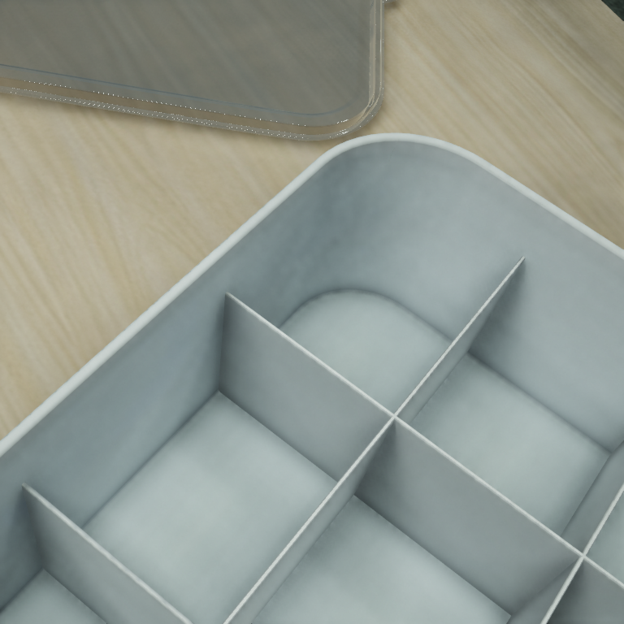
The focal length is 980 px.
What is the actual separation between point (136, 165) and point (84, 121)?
30 mm

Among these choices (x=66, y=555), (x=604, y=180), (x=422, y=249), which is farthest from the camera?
(x=604, y=180)

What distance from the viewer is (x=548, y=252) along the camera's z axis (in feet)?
0.994

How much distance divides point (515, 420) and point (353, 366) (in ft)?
0.193

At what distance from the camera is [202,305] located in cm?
27.2

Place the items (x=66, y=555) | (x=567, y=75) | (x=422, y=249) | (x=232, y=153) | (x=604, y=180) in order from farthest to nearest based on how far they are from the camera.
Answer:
(x=567, y=75) → (x=604, y=180) → (x=232, y=153) → (x=422, y=249) → (x=66, y=555)

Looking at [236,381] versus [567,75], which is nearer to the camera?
[236,381]

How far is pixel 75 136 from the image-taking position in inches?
15.03

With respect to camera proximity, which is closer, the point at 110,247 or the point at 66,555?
the point at 66,555

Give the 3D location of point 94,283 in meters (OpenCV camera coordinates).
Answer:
(-0.077, -0.010, 0.346)

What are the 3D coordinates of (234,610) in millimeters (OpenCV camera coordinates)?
(-18, 70, 230)

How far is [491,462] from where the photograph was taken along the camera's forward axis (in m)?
0.325

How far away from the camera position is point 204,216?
14.60 inches

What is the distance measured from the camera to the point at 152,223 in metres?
0.365

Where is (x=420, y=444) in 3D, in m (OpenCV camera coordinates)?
(0.030, 0.036, 0.268)

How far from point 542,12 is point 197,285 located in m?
0.294

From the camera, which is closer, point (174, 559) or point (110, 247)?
point (174, 559)

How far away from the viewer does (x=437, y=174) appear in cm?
30.8

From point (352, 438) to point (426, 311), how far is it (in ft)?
0.250

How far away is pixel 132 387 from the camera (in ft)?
0.859

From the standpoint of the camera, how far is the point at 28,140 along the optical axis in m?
0.377

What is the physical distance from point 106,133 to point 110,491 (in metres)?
0.158

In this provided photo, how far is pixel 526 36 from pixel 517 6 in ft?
0.070
